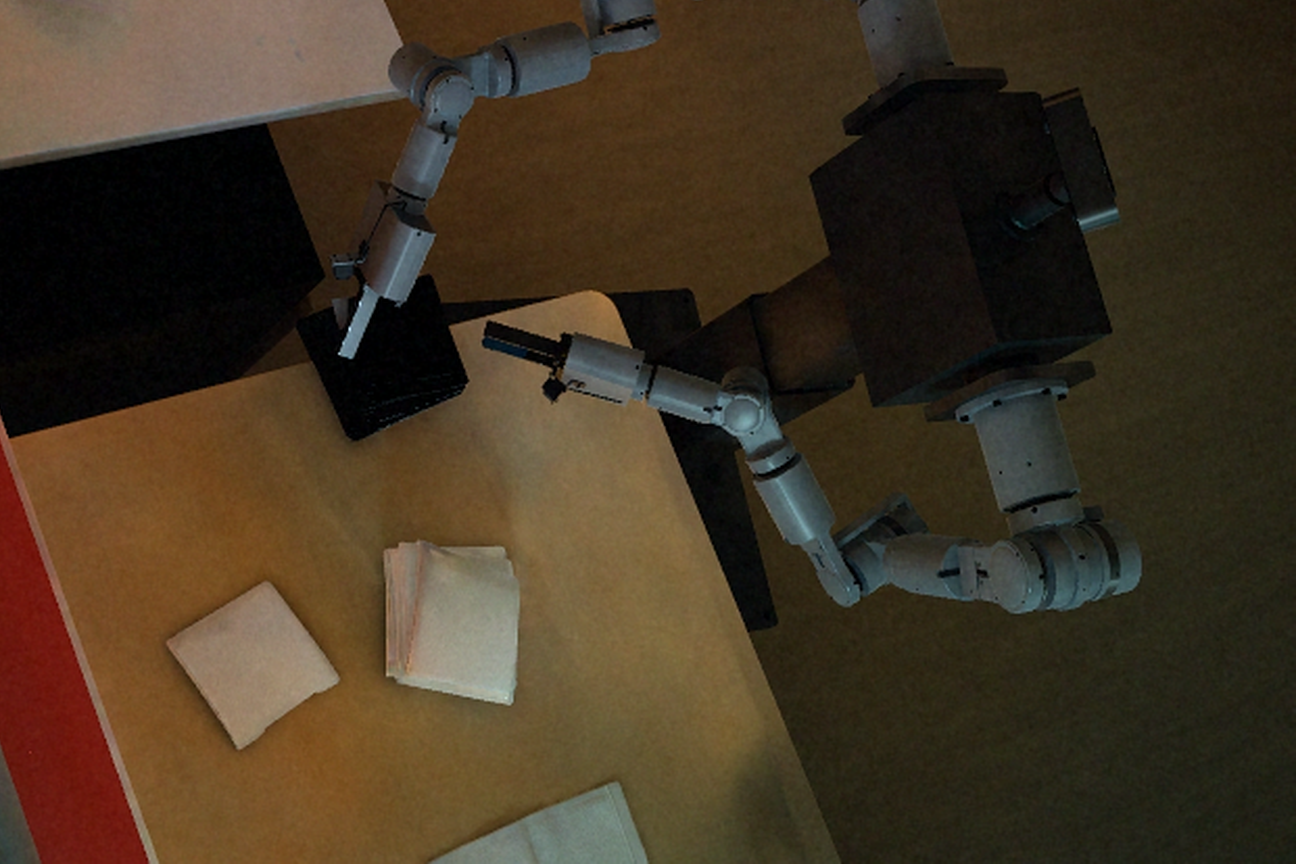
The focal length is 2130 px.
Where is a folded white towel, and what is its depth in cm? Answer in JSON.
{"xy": [259, 673], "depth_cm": 242.3}
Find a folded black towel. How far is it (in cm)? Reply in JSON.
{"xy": [389, 408], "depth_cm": 252.6}
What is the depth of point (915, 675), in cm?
380.7
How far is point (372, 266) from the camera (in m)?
2.40
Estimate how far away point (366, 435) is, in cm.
255.4
